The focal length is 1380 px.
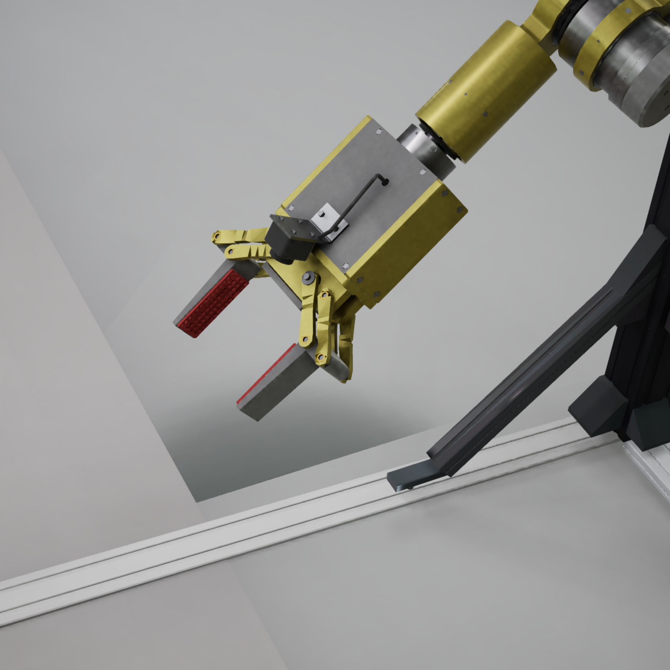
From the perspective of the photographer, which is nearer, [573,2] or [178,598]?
[573,2]

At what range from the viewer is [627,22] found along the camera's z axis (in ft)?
2.852

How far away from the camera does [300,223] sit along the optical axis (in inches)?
36.00

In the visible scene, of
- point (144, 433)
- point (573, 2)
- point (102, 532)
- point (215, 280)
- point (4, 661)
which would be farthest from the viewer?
point (144, 433)

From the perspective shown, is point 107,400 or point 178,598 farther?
point 107,400

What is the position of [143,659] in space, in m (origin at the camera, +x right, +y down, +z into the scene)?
(-0.241, 0.409, 1.736)

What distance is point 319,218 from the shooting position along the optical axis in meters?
0.925

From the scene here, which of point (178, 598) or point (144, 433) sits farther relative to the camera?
point (144, 433)

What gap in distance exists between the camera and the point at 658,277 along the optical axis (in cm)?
187.9

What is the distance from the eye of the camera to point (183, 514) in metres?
1.922

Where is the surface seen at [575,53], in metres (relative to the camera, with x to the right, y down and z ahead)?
(0.156, -0.183, 0.893)

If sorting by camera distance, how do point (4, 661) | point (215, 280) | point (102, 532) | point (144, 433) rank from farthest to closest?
point (144, 433) → point (102, 532) → point (4, 661) → point (215, 280)

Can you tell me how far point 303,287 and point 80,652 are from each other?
0.977m

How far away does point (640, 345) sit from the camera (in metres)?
1.959

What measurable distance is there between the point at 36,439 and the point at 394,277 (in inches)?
47.52

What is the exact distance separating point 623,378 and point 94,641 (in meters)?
0.840

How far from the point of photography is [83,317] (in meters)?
2.222

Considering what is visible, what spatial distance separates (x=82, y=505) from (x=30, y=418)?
0.194m

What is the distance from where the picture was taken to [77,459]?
198.7cm

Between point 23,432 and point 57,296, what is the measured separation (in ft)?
1.035

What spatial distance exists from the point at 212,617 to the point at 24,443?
0.418m

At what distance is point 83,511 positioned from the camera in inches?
75.33

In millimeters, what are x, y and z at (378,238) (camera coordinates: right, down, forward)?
(28, -63, 895)
